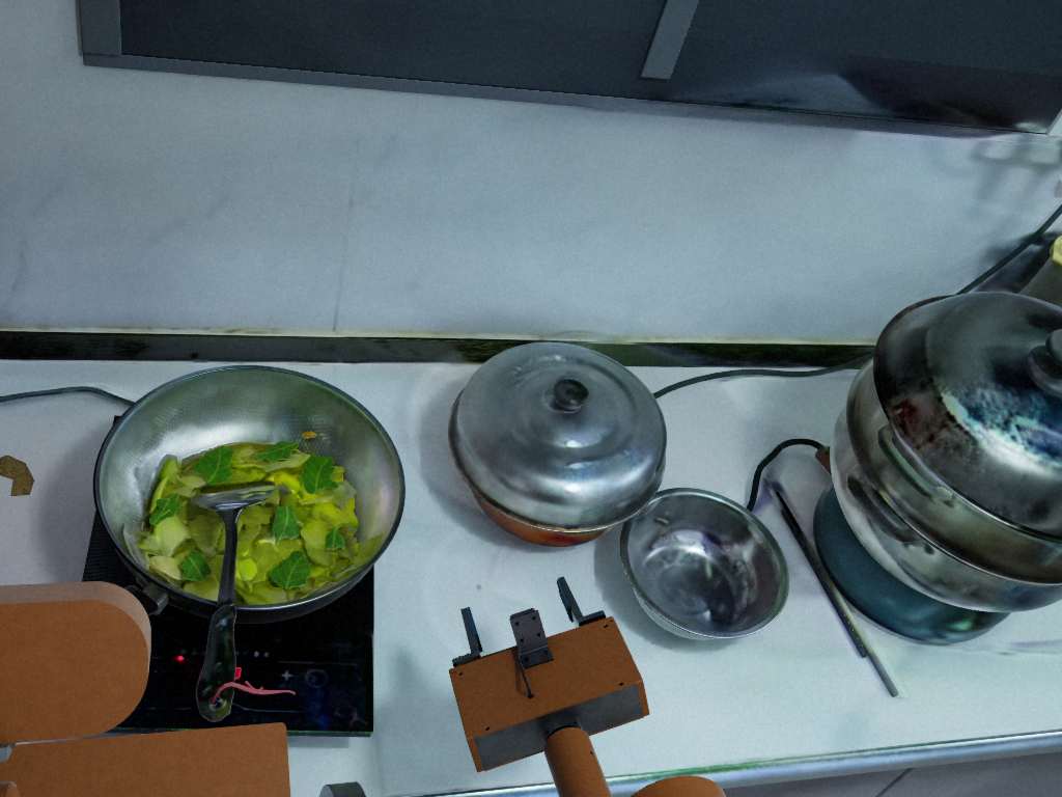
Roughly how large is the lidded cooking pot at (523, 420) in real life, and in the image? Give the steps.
Actual size: about 25.7 cm
Edge pixels: (454, 403), (664, 473)
Size in pixels = sqrt((664 - 454)^2 + (473 - 403)^2) = 221 px
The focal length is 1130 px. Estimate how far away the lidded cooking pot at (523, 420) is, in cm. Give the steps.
Distance from the camera = focal length * actual size / size in pixels = 1130 * 25.7 / 221 = 131.4 cm
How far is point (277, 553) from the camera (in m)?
1.167
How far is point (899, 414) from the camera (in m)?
1.213
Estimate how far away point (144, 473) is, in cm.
120.3
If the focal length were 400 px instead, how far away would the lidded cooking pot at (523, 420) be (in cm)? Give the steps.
Distance from the camera = focal length * actual size / size in pixels = 400 * 25.7 / 221 = 46.5 cm
